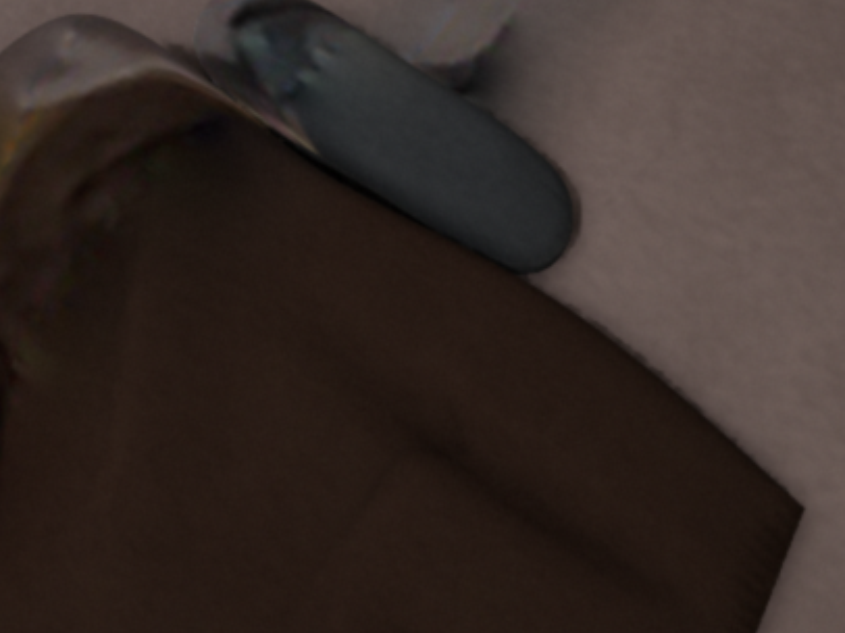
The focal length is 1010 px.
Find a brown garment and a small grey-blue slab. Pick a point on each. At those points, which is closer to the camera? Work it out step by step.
Brown garment: pixel (92, 544), depth ≈ 33.6 cm
Small grey-blue slab: pixel (365, 119), depth ≈ 38.0 cm
Compare the depths: 33.6 < 38.0
Closer: brown garment
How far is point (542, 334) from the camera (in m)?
0.362
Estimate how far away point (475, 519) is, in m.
0.346
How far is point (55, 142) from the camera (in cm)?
36.7
